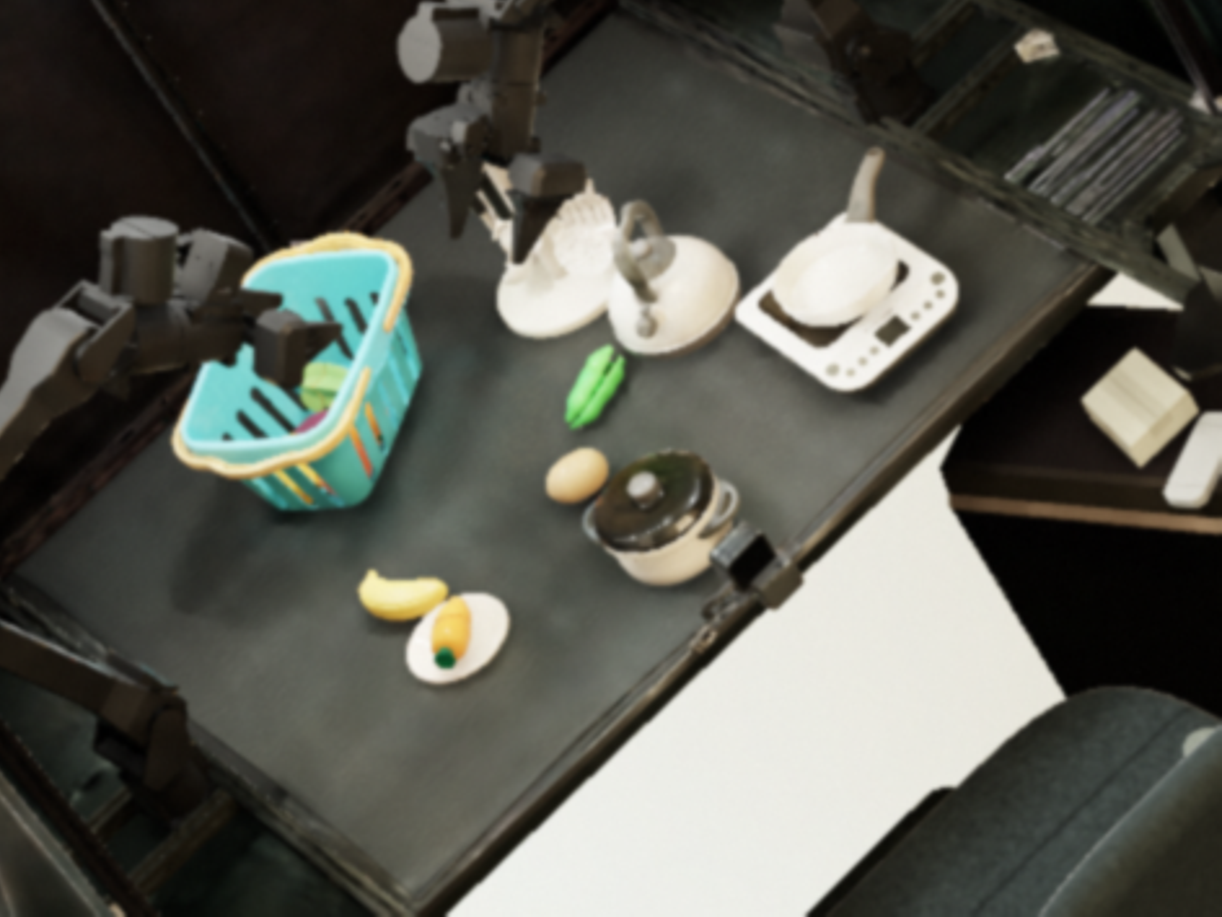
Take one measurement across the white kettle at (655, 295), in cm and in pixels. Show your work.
Actual size ~ 11.8 cm
Edges: (624, 346), (693, 237)
Apparent size = sqrt((693 - 624)**2 + (346 - 237)**2) = 129 px
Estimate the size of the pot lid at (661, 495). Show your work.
Actual size ~ 11.6 cm
Edges: (598, 538), (709, 464)
Apparent size = sqrt((709 - 598)**2 + (538 - 464)**2) = 133 px
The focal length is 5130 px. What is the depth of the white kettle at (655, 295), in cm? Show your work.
Depth = focal length * actual size / apparent size = 5130 * 11.8 / 129 = 469.3 cm
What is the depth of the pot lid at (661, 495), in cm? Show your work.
Depth = focal length * actual size / apparent size = 5130 * 11.6 / 133 = 447.4 cm
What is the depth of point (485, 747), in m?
4.440
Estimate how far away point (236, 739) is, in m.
4.601
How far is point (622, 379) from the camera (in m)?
4.683
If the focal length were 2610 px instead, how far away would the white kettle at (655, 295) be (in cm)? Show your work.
Depth = focal length * actual size / apparent size = 2610 * 11.8 / 129 = 238.7 cm
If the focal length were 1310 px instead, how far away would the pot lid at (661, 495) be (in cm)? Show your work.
Depth = focal length * actual size / apparent size = 1310 * 11.6 / 133 = 114.3 cm
